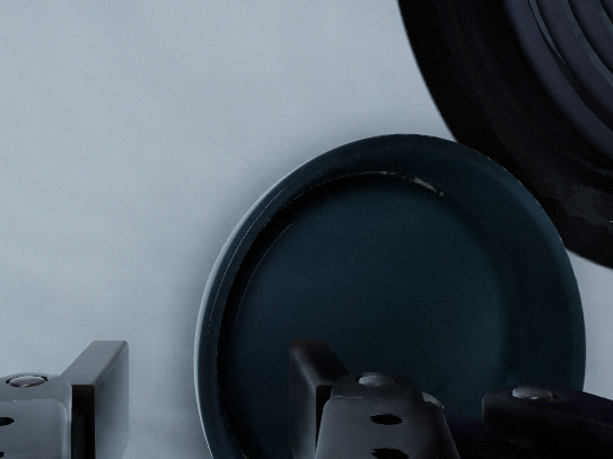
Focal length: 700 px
In this picture, pixel (x=401, y=122) is left of the gripper or right? Answer: right
Pixel (x=401, y=122) relative to the end effector axis, up/down, as seen from the wrist camera (millimetres)? Answer: up by 62 millimetres
What left-right and up-down translation of the end effector aligns it with pixel (x=241, y=142), leaving depth alone (millimetres)? Answer: right by 8 millimetres; up by 54 millimetres
How far should the fingers shift up or down, in the wrist frame, to be in line with pixel (x=174, y=187) (millimetres)? Answer: up by 41 millimetres
teleop check: sideways distance from claw to pixel (x=174, y=187) (millimetres)? Answer: left by 11 millimetres
Give the along-axis distance from the fingertip plane to pixel (x=401, y=122). Measure in millimetres. Answer: around 87 millimetres
